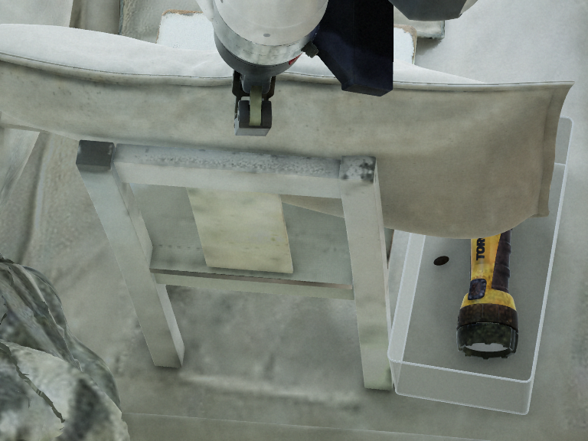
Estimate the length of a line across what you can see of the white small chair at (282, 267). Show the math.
Physical span ≈ 26.9 cm
Opposite edges: (116, 258), (388, 273)
Span in the image = √((388 − 116)² + (273 − 258)²) = 272 px
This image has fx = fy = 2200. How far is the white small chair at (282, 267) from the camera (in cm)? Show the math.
Depth = focal length × physical span ÷ span in the image = 2200 × 26.9 ÷ 272 = 217.6 cm
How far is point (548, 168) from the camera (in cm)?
209.5
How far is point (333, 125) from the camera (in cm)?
190.7
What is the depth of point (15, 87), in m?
1.922
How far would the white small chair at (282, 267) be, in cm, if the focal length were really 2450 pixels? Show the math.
Depth = focal length × physical span ÷ span in the image = 2450 × 26.9 ÷ 272 = 242.3 cm
